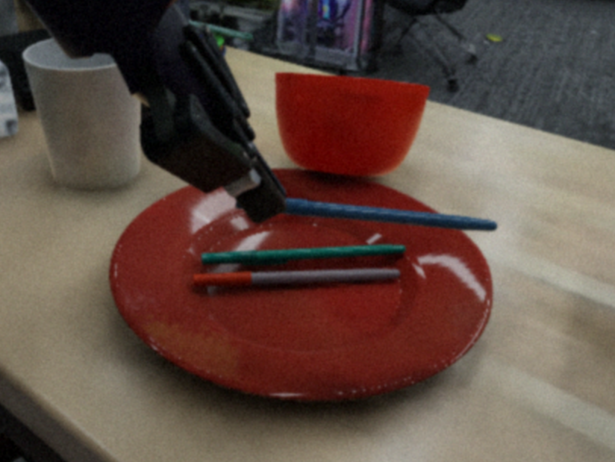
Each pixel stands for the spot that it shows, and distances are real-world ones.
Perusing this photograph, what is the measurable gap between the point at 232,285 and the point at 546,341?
0.213m

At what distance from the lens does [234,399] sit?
1.230ft

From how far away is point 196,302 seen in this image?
0.432 metres

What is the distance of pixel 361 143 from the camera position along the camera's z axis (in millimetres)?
527

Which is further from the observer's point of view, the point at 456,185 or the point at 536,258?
the point at 456,185

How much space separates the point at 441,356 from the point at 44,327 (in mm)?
252

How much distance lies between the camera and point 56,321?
1.369 ft

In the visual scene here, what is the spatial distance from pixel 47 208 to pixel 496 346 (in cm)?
37.3

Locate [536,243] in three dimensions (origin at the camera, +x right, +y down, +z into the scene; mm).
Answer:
(187, 9, 539)

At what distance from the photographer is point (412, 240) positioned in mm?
500

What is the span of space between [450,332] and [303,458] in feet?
0.399

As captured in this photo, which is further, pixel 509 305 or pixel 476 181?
pixel 476 181

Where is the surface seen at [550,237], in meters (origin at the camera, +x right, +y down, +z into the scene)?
(0.201, 0.004, 0.549)

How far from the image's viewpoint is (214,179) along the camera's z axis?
0.966 feet

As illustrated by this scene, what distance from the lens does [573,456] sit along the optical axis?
0.362 meters

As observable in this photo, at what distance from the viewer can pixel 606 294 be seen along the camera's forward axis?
19.17 inches

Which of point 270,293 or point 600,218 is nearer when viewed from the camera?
point 270,293
